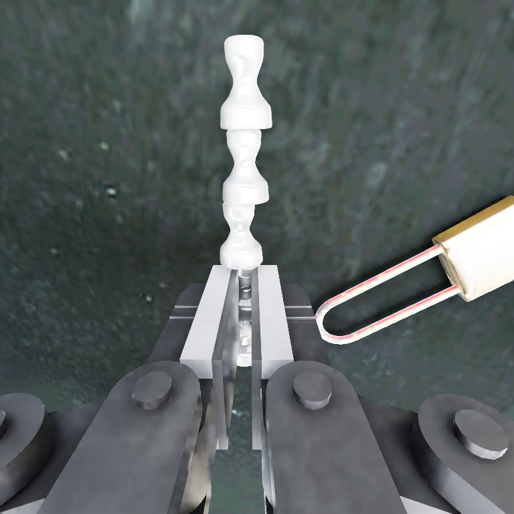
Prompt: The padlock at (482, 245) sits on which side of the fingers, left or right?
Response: right

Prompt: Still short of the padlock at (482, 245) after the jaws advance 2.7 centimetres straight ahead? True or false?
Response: True.

